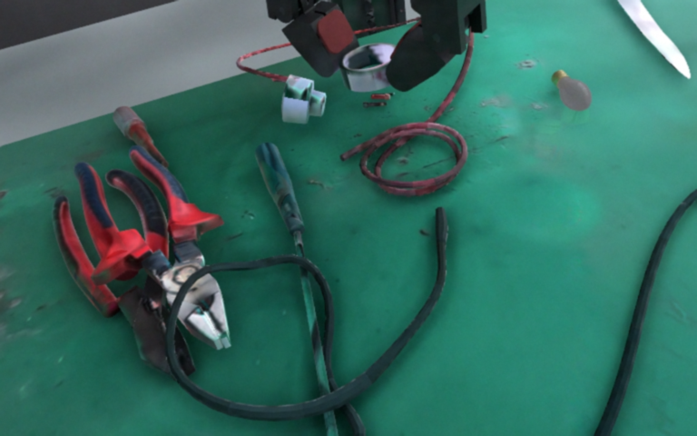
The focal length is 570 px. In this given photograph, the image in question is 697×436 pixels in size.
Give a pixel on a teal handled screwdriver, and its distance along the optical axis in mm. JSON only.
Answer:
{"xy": [269, 155], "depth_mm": 426}

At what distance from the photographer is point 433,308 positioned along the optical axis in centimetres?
31.9

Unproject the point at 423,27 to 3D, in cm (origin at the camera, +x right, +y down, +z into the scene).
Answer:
(5.1, -13.1, 39.5)

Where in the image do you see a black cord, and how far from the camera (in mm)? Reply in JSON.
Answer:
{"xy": [273, 411], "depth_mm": 278}

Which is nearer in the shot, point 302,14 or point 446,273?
point 446,273

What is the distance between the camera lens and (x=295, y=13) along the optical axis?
46.5 centimetres

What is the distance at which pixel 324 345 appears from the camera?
1.034 feet

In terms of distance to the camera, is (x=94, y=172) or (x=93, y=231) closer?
(x=93, y=231)

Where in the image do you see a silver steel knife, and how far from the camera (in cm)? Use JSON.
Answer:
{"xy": [638, 13], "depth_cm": 52.5}

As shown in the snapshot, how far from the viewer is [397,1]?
1.077 meters

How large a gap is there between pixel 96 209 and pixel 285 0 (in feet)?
0.709

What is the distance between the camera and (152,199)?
0.417 meters

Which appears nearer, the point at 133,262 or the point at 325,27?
the point at 133,262

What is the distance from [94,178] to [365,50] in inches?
9.44

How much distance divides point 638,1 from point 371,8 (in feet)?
2.006

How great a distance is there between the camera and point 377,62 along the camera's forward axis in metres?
0.493

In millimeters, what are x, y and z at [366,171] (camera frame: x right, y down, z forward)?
(13, -33, 411)

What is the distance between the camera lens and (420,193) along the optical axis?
39.6cm

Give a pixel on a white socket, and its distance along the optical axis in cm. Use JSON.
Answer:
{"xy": [303, 107], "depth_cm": 45.9}

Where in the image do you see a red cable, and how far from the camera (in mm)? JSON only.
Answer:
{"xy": [388, 185], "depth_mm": 397}

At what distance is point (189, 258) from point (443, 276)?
15.9 cm

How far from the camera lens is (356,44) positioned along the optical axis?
0.491 m
